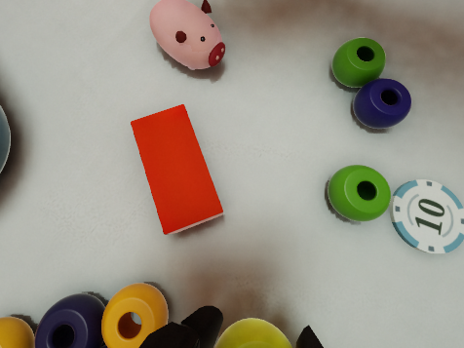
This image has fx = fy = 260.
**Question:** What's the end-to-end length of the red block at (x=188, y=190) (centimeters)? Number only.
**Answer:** 6.0

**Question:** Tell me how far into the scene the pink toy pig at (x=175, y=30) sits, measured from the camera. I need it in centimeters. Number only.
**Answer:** 15.0

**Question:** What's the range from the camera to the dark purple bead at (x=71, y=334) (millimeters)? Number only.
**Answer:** 129

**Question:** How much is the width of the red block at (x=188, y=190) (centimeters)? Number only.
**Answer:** 2.9

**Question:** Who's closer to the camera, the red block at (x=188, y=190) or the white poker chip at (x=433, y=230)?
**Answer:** red block

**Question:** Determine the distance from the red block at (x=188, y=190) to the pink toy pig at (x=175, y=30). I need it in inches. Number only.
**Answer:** 3.6

